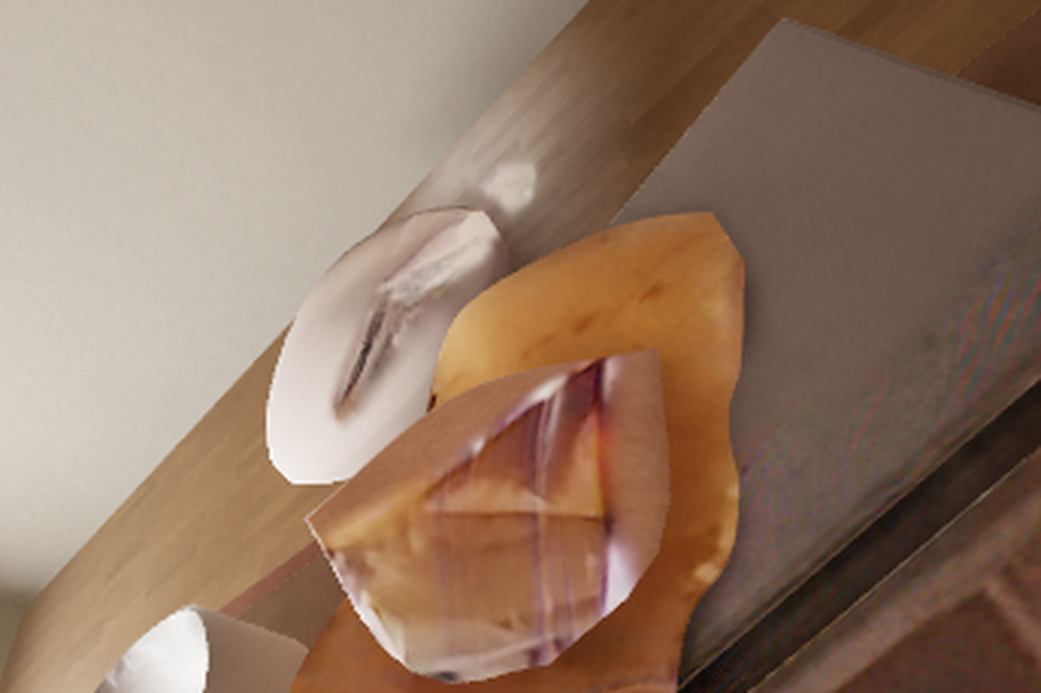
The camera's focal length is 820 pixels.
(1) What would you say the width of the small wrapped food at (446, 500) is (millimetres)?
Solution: roughly 146 millimeters
